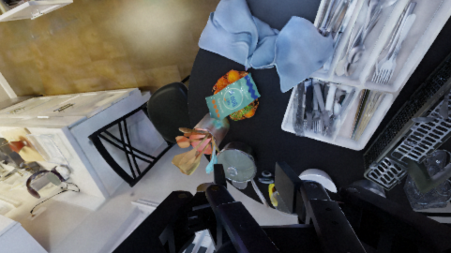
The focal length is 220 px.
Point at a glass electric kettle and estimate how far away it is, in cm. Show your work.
Location: (52, 182)
Opposite edges: (38, 170), (53, 190)
Apparent size = √((53 - 38)² + (190 - 170)²) = 25 px
Actual size ≈ 18.2 cm
Distance from the camera = focal length × actual size / apparent size = 220 × 18.2 / 25 = 160.2 cm
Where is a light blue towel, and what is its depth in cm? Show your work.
Location: (235, 17)
Opposite edges: (213, 11), (318, 69)
Apparent size = √((318 - 213)² + (69 - 11)²) = 120 px
Actual size ≈ 40.5 cm
Distance from the camera = focal length × actual size / apparent size = 220 × 40.5 / 120 = 74.2 cm
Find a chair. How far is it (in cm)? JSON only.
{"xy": [168, 110], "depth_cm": 147.3}
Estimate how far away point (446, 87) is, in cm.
52.2
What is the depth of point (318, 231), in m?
0.084
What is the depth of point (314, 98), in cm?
75.4
